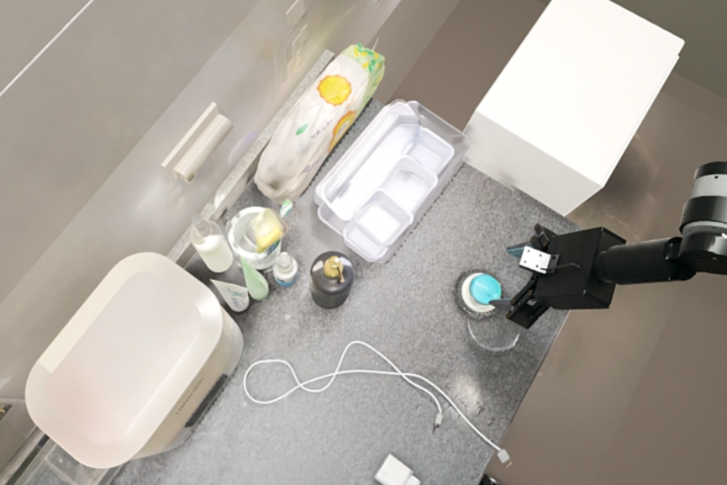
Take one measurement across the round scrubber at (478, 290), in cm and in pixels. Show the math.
Real size: about 8.7 cm
Edges: (470, 316), (486, 270)
Size in pixels = sqrt((486 - 470)^2 + (316 - 270)^2) = 49 px
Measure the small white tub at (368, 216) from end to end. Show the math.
Real size: about 8.4 cm
Edges: (363, 201), (400, 234)
Size in pixels = sqrt((400 - 363)^2 + (234 - 201)^2) = 50 px
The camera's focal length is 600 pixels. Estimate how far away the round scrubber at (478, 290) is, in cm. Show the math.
Distance from the camera = focal length * real size / size in pixels = 600 * 8.7 / 49 = 106.5 cm
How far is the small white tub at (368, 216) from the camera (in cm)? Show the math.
Distance from the camera = focal length * real size / size in pixels = 600 * 8.4 / 50 = 100.8 cm
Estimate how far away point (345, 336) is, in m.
1.034
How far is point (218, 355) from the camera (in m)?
0.798
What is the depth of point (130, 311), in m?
0.744
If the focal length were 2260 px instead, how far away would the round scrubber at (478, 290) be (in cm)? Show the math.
Distance from the camera = focal length * real size / size in pixels = 2260 * 8.7 / 49 = 401.3 cm
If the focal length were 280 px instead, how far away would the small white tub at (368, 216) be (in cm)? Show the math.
Distance from the camera = focal length * real size / size in pixels = 280 * 8.4 / 50 = 47.0 cm
